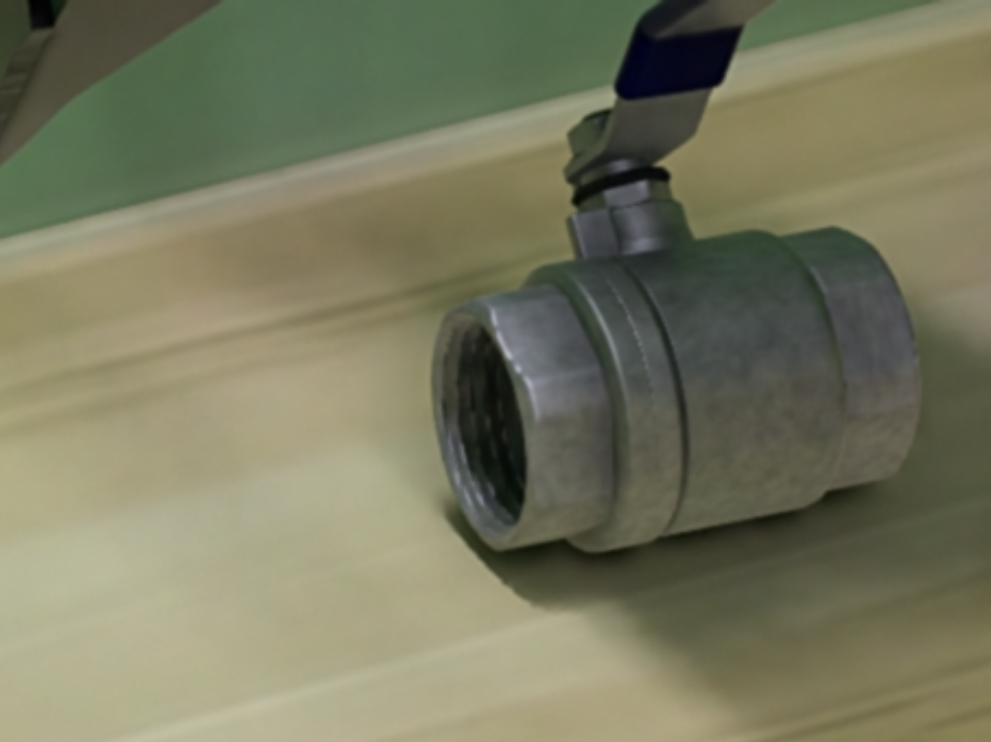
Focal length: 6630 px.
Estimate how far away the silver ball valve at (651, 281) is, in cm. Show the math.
Physical span ≈ 6.3 cm
Opposite edges: (613, 105), (706, 526)
Span in pixels = √((706 - 613)² + (526 - 105)²) = 431 px
Distance from the camera = focal length · physical span / span in pixels = 6630 · 6.3 / 431 = 96.9 cm
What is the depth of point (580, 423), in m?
0.955
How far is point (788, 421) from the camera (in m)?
0.962
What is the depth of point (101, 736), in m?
0.943
